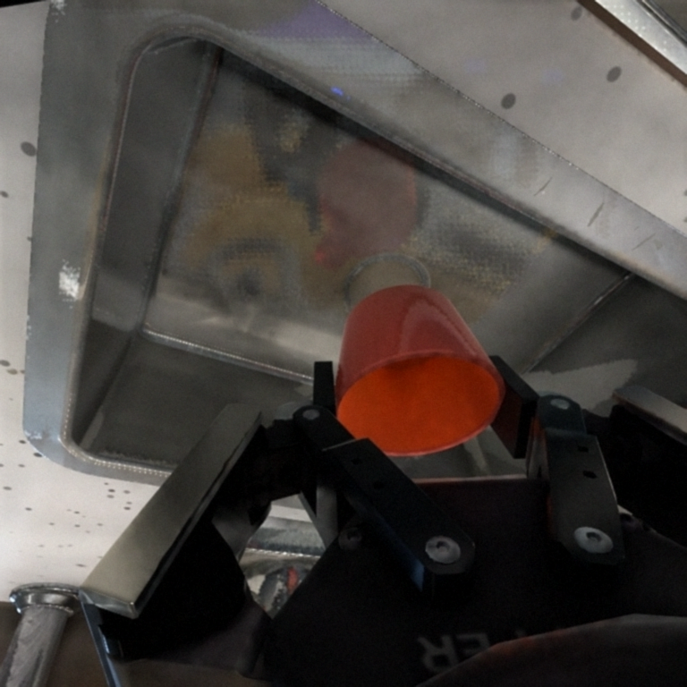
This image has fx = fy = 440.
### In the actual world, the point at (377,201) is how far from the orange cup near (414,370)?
7.3 cm

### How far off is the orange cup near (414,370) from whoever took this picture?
18.6 cm

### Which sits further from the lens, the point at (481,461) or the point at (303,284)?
The point at (481,461)

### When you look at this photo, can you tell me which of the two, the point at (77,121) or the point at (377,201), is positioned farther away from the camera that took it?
The point at (377,201)

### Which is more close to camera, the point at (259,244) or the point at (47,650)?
The point at (259,244)

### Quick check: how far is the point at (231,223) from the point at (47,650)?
26.4 cm

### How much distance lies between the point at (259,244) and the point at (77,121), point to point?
10.3 cm

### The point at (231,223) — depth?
18.5 cm

